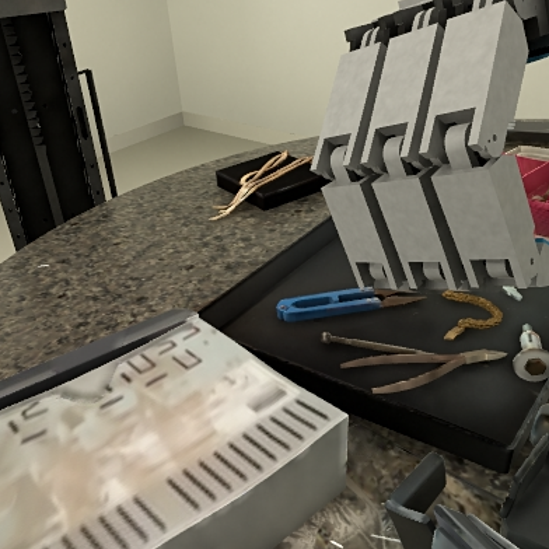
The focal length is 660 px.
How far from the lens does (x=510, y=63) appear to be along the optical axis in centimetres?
26.4

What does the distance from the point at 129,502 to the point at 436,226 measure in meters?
0.177

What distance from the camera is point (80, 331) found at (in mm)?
487

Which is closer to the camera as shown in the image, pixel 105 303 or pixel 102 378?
pixel 102 378

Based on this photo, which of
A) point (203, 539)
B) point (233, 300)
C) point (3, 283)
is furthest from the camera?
point (3, 283)

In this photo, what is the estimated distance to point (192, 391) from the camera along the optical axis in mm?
336

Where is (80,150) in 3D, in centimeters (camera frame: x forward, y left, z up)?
(92.5, 26.9, 17.0)

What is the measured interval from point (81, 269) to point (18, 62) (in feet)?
1.337

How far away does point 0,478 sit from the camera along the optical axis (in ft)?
0.946

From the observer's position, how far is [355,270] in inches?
13.29

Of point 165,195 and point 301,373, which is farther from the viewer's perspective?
point 165,195

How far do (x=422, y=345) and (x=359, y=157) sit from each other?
182mm

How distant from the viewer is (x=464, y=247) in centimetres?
28.4

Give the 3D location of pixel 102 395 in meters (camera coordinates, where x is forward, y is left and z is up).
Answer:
(0.336, 0.088, -0.063)

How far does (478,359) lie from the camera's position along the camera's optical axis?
1.351 feet

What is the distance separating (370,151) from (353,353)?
181 mm

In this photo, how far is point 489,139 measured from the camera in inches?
10.00
